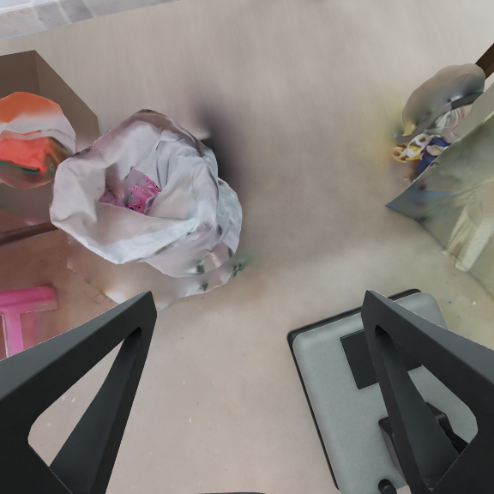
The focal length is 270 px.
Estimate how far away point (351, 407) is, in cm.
76.6
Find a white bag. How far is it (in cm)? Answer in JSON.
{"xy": [171, 221], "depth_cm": 69.7}
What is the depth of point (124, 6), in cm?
36.8
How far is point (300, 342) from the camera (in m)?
0.802
